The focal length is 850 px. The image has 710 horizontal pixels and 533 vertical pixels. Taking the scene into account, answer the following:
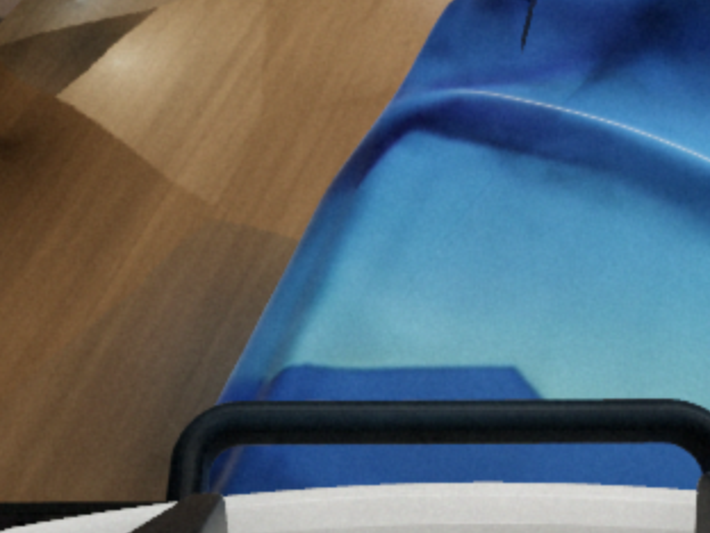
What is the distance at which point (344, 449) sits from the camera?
0.359 metres

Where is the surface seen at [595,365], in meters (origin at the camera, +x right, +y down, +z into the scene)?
(0.107, 0.044, 0.375)

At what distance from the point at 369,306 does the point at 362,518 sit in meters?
0.255

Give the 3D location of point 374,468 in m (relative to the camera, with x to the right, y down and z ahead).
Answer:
(0.008, 0.085, 0.354)

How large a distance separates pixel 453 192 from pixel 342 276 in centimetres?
7.5

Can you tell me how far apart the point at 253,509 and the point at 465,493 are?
0.120ft

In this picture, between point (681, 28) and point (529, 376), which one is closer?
point (529, 376)

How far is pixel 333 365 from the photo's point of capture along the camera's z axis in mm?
381

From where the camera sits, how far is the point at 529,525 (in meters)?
0.141

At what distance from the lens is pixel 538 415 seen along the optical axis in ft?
0.629

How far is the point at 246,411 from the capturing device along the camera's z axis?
194mm

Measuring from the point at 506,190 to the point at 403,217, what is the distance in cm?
5.5

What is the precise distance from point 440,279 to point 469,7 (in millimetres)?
158

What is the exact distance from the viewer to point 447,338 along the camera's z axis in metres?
0.386

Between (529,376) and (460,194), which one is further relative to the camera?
(460,194)

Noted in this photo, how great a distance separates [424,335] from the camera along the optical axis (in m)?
0.387

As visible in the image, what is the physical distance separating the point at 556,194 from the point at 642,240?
0.158ft

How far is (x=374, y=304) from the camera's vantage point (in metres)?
0.397

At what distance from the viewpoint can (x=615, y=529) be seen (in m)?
0.140

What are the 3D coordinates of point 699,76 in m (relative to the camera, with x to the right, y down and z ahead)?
(0.187, -0.103, 0.458)

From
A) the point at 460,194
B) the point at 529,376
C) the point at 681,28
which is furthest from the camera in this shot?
the point at 681,28

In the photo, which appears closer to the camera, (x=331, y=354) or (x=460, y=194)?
(x=331, y=354)

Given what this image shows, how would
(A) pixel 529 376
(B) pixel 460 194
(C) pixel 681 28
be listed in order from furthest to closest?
(C) pixel 681 28 → (B) pixel 460 194 → (A) pixel 529 376
